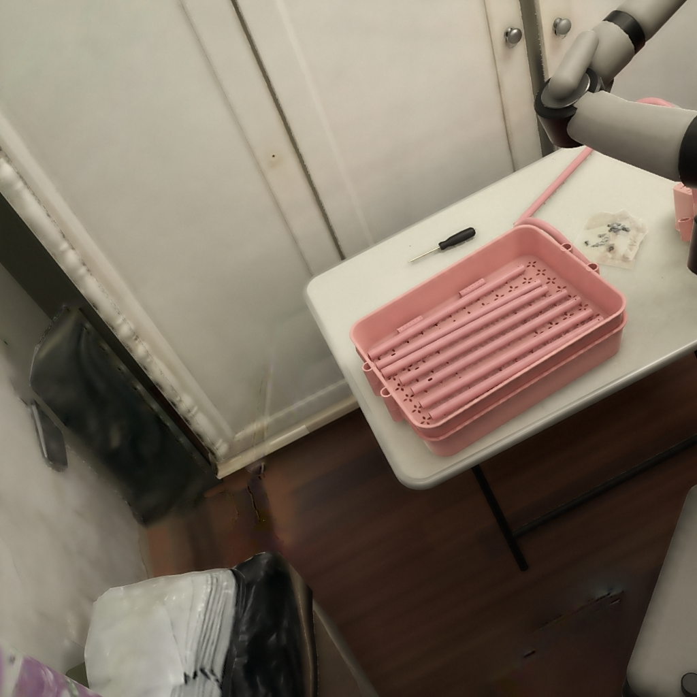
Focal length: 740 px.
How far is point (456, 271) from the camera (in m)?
1.38
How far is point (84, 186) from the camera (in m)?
1.48
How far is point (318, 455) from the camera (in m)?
2.19
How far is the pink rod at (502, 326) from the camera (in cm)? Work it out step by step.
Physical span ≈ 33.5 cm
Endpoints: (400, 381), (566, 292)
Span in the image = sqrt((566 - 400)^2 + (381 - 292)^2) = 188 px
Distance = focal length * physical span / span in the image = 740 * 33.5 / 188 = 131.9 cm
